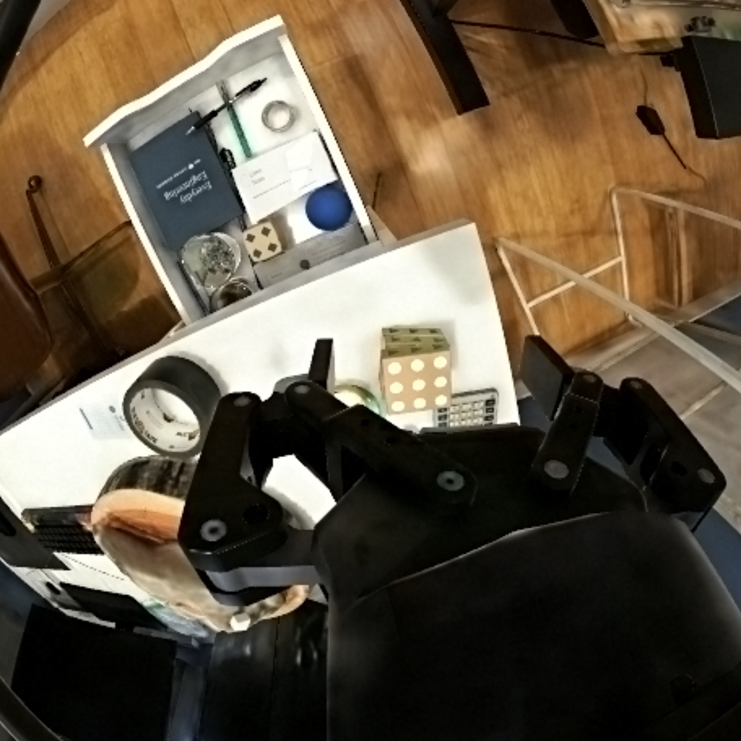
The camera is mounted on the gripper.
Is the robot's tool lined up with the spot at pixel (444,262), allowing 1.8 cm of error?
Nope.
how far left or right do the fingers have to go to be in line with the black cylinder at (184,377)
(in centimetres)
19.8 cm to the left.
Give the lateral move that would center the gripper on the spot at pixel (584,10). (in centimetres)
22.5 cm to the right.
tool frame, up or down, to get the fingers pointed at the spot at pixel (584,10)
Up.
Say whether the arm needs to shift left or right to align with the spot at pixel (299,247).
Left.
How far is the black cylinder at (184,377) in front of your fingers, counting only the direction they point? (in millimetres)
126 mm.
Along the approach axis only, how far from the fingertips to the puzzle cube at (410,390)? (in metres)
0.104 m.
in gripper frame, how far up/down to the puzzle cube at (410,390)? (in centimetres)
9.4 cm down.
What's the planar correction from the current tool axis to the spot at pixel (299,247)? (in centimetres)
11.6 cm to the left and 2.6 cm down.
